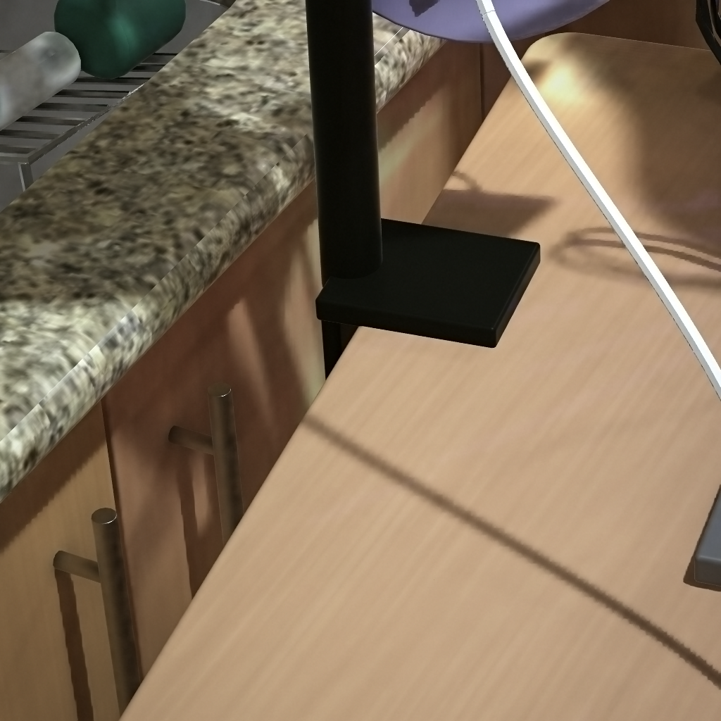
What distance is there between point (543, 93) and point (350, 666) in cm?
43.1

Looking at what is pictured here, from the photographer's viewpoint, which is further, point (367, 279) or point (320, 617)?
point (367, 279)

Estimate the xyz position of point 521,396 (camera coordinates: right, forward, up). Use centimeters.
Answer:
(6.9, 110.5, -1.5)

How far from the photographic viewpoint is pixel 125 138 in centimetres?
123.7

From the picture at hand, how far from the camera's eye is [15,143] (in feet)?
4.992

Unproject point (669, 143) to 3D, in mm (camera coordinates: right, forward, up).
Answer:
(152, 1265, 106)

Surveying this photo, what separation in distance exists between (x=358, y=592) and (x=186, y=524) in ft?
1.028

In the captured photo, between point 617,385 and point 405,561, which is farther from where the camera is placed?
point 617,385

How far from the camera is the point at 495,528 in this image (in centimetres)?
103.5

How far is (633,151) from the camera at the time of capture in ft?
4.138

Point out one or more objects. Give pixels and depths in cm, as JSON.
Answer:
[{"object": "sink rack", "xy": [29, 160], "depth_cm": 127.9}]

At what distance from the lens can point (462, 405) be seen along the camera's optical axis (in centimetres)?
110.2

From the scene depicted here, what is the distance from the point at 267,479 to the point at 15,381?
4.50 inches

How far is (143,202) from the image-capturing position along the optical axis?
1.190m

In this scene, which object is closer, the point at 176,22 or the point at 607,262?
the point at 607,262

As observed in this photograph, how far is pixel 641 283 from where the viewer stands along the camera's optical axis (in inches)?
46.04

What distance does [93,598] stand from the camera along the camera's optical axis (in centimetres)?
123.8

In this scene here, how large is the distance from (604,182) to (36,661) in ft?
1.161
